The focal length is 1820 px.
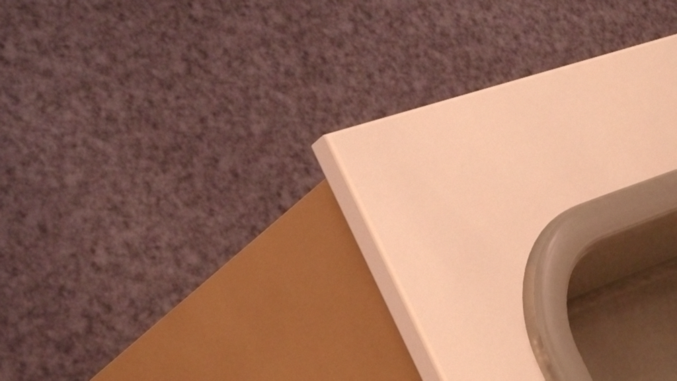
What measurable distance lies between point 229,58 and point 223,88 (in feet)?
0.088

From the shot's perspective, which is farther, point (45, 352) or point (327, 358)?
point (45, 352)

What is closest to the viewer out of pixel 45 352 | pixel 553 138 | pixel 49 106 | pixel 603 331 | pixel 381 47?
pixel 553 138

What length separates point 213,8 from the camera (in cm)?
137.1

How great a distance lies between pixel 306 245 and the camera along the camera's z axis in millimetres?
587

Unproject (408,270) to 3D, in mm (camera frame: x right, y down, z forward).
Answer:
(21, 24, 542)

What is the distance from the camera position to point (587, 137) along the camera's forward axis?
0.600 m

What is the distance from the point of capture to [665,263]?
0.675 m

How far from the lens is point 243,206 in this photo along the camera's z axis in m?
1.312

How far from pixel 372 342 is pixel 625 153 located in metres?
0.109

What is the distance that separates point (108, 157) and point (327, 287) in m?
0.709

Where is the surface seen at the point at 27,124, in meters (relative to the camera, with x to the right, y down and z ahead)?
(-0.214, -0.046, 1.252)

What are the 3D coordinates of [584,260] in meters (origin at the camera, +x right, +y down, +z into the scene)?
(0.080, 0.023, 0.593)

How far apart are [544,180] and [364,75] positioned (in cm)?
84.0

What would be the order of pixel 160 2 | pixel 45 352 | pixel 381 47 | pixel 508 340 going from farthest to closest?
1. pixel 381 47
2. pixel 160 2
3. pixel 45 352
4. pixel 508 340

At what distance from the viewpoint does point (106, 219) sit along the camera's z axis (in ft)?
4.106

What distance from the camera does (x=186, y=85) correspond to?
1.330m

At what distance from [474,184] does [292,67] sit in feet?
2.710

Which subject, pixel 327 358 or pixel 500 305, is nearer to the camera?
pixel 500 305

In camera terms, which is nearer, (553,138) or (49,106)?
(553,138)

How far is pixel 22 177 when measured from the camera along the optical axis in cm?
123.3

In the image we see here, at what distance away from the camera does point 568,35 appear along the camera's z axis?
1.546m

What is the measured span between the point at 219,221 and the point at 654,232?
2.330 feet
